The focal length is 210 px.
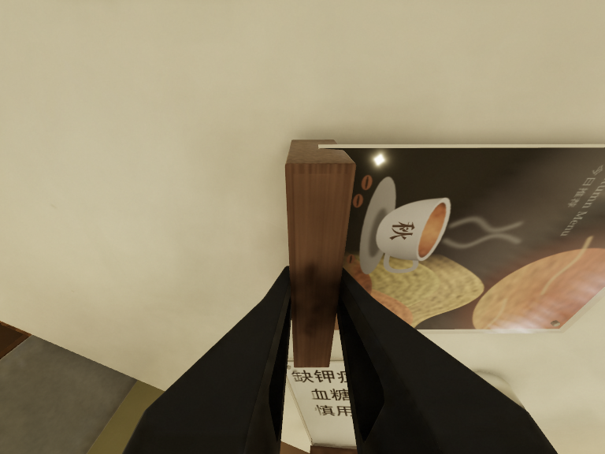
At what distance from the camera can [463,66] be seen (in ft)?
0.285

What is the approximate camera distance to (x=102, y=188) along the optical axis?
0.139 m

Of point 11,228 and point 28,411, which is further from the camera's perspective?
point 28,411

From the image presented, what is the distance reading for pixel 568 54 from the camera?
3.22 inches

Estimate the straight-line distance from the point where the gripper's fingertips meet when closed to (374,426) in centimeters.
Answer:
6.2

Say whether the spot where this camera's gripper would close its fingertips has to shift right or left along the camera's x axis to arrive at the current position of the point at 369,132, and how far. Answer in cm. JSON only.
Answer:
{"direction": "right", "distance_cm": 2.8}

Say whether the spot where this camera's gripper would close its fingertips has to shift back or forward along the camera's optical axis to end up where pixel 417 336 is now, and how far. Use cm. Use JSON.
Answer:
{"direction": "back", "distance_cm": 5.6}

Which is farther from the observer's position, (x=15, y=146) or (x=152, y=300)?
(x=152, y=300)

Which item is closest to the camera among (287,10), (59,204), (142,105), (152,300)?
(287,10)

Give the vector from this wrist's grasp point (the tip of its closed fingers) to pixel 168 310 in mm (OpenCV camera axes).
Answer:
(-139, 59, 96)

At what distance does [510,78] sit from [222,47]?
0.126 meters

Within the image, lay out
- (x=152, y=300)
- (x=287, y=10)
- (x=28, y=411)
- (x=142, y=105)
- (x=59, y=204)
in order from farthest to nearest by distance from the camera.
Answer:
(x=28, y=411) → (x=152, y=300) → (x=59, y=204) → (x=142, y=105) → (x=287, y=10)

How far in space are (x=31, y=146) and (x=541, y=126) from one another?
28.2cm

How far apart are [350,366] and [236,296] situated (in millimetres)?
127

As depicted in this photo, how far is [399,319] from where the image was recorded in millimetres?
61

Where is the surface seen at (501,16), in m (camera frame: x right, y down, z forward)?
(0.076, -0.080, 0.078)

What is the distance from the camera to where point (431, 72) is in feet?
0.293

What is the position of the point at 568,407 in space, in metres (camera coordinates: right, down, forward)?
(0.278, 0.188, 0.214)

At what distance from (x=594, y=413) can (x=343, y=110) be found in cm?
39.8

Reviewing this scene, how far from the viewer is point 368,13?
3.22 inches

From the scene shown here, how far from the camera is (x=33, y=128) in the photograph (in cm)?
12.2

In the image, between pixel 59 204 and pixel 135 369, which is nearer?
pixel 59 204

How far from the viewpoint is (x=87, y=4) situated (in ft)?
0.296

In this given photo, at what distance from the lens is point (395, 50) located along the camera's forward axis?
3.41 inches

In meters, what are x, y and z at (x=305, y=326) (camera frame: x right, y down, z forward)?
(0.001, 0.052, 0.108)

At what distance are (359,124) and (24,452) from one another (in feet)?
1.675

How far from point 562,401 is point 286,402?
0.308m
